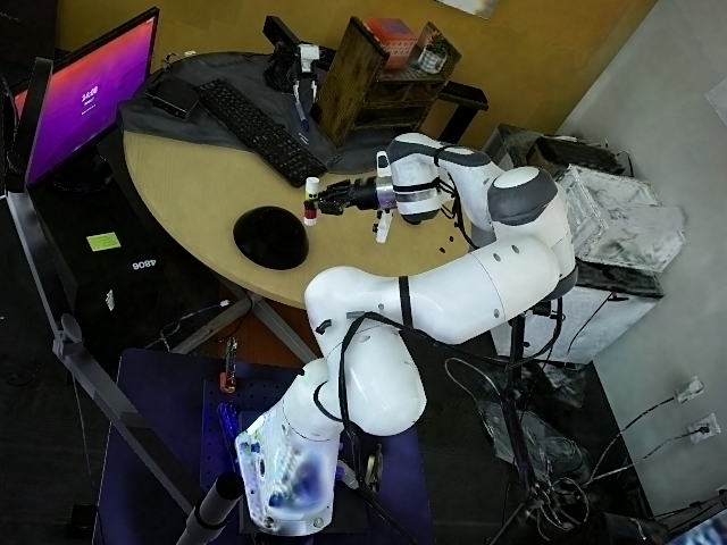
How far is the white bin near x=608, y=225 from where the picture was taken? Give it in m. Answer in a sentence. I'd say 2.31 meters.
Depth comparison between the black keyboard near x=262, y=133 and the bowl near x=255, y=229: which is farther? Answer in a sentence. The more distant is the black keyboard.
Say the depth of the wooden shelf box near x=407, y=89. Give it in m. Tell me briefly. About 1.89 meters.
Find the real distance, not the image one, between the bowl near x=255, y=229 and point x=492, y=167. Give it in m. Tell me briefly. Around 0.63 meters, point to point.
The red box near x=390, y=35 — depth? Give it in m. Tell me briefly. Maybe 1.76 meters.
